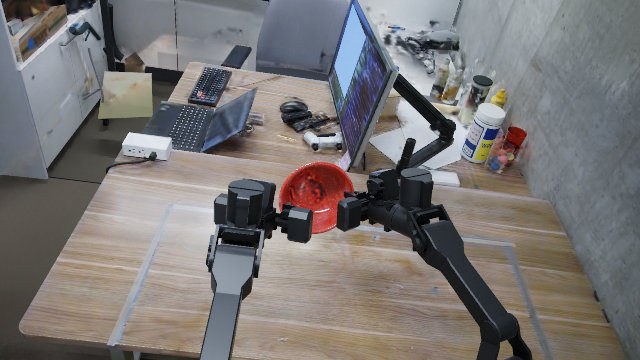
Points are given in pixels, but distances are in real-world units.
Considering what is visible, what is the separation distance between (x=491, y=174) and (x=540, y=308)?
0.695 m

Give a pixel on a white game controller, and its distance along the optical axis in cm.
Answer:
(335, 142), 189.9 cm

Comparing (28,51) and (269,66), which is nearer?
(28,51)

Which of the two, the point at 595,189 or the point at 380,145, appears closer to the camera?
the point at 595,189

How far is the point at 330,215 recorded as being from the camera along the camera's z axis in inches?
43.00

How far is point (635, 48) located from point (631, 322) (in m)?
0.767

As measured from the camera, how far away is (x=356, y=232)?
1.488m

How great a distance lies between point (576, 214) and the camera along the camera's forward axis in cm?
158.7

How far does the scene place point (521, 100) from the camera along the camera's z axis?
6.862 ft

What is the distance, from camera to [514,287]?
1412 mm

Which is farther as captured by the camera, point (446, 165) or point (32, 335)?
point (446, 165)

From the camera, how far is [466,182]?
6.177 feet

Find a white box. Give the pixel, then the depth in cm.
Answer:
[140, 150], 158.1 cm

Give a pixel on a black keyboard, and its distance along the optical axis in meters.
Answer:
(213, 86), 2.098 meters

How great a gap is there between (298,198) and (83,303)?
575 millimetres

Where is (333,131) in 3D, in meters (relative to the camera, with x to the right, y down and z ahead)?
(0.055, -0.197, 2.015)

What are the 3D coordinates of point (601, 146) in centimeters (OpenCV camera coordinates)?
(85.9, -10.2, 151.3)

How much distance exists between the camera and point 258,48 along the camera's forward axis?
267.8cm

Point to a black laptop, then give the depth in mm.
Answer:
[191,121], 1889 mm

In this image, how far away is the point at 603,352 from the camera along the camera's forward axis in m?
1.284

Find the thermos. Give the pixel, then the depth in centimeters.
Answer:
(477, 84), 208.7 centimeters

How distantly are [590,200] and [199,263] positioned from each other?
1182mm

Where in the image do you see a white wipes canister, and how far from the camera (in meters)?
[474, 141], 1.952 meters
